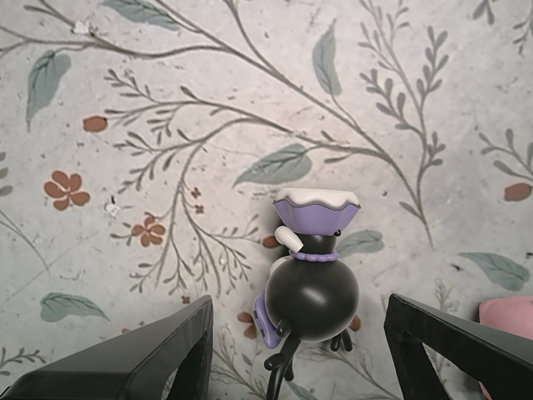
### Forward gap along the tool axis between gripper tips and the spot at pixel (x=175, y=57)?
2.9 cm

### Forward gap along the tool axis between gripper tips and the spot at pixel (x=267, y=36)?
3.1 cm

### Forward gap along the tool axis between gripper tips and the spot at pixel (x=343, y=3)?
3.2 cm

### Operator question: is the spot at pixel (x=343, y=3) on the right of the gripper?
yep

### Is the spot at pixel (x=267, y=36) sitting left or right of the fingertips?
left

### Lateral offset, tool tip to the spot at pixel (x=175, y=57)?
4.7 cm to the left

